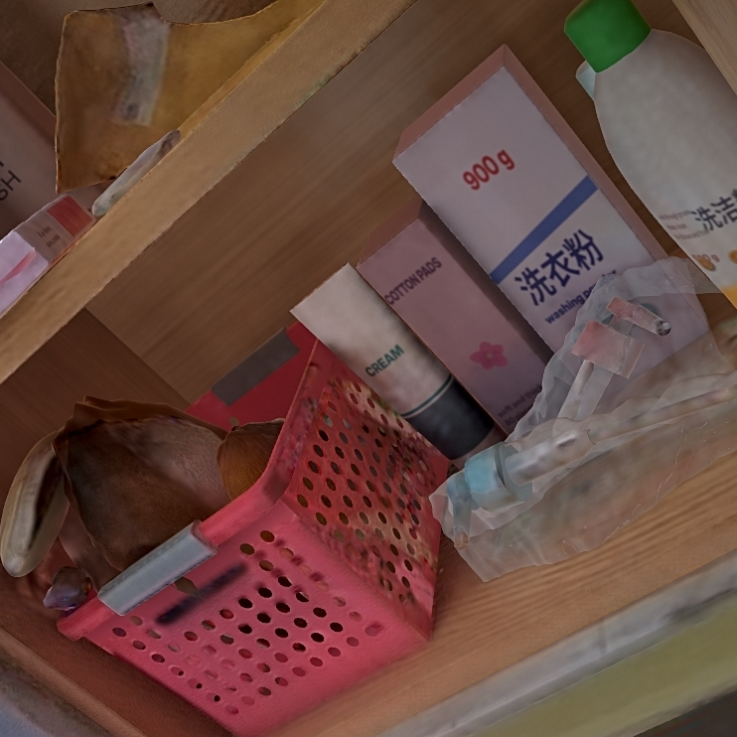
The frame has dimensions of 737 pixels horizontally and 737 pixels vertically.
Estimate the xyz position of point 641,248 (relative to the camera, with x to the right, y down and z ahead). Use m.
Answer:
(0.155, -0.068, 0.537)

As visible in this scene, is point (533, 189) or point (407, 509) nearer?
point (533, 189)

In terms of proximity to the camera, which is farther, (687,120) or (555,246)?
(555,246)

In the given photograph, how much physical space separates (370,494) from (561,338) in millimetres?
148

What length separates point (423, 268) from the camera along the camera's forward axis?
54.2 cm

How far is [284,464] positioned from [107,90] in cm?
24.3

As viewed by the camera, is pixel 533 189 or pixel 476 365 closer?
pixel 533 189

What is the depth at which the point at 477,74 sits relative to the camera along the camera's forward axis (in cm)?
53.9

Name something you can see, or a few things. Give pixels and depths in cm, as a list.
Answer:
- pink plastic basket (268,381): 69.3 cm

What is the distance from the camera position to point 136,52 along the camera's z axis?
1.774 feet

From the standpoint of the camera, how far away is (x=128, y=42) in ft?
1.746

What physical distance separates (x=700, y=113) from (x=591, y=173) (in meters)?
0.112

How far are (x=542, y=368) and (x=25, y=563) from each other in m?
0.314

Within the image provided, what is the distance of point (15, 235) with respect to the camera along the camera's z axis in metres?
0.401

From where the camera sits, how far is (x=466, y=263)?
54.9cm

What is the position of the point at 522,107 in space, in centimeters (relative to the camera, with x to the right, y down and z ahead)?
(8.3, -13.9, 51.1)

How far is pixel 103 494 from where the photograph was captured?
0.507 metres

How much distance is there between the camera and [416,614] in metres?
0.530
